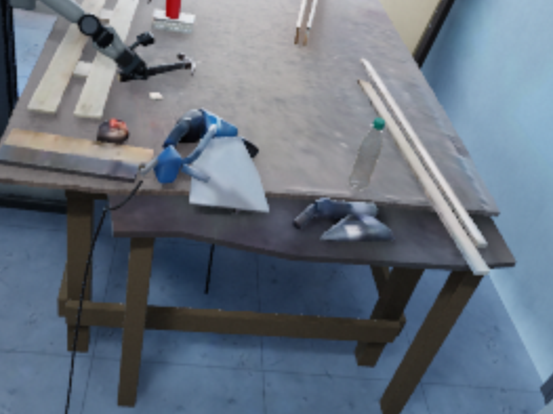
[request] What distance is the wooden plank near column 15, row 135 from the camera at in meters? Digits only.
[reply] 1.57
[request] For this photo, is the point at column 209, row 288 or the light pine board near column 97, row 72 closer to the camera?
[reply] light pine board near column 97, row 72
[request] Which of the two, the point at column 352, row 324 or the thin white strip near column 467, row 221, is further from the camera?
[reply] point at column 352, row 324
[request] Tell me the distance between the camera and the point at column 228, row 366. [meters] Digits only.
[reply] 2.20
